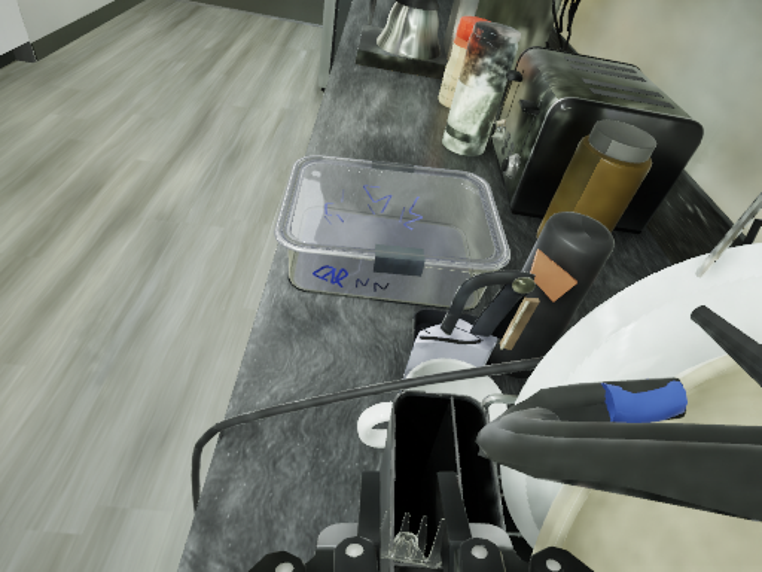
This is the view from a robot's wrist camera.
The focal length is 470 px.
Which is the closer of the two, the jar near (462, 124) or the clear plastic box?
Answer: clear plastic box
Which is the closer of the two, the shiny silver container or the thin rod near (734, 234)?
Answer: thin rod
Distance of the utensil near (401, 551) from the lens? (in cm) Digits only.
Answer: 16.4
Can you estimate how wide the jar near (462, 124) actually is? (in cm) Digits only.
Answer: 8.3
